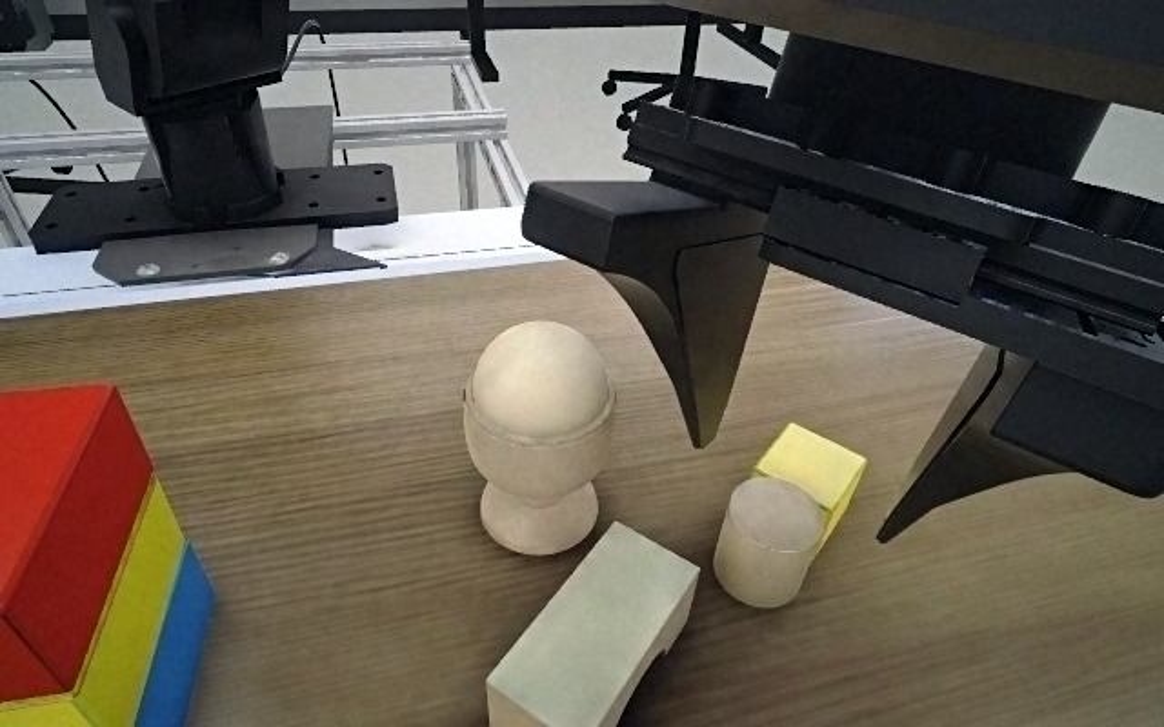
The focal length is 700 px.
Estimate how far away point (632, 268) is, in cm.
13.1
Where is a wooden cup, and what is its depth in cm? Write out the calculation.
Pixel: (542, 478)
Edge pixels: (473, 460), (603, 464)
Apparent span = √((603 − 473)² + (464 − 460)²) = 130 px
Actual span ≈ 4.0 cm
Depth = focal length × actual span / apparent span = 700 × 4.0 / 130 = 21.5 cm
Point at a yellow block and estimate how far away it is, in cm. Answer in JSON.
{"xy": [102, 682], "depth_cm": 14.9}
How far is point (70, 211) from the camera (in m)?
0.408
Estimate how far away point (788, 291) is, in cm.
37.3
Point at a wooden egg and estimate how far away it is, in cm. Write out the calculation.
Pixel: (557, 384)
Edge pixels: (475, 379), (607, 379)
Apparent span = 607 − 475 = 132 px
Actual span ≈ 3.9 cm
Depth = focal length × actual span / apparent span = 700 × 3.9 / 132 = 20.7 cm
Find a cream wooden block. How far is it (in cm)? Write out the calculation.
Pixel: (652, 589)
Edge pixels: (542, 610), (639, 678)
Apparent span = √((639 − 542)² + (678 − 610)²) = 118 px
Actual span ≈ 3.1 cm
Depth = focal length × actual span / apparent span = 700 × 3.1 / 118 = 18.4 cm
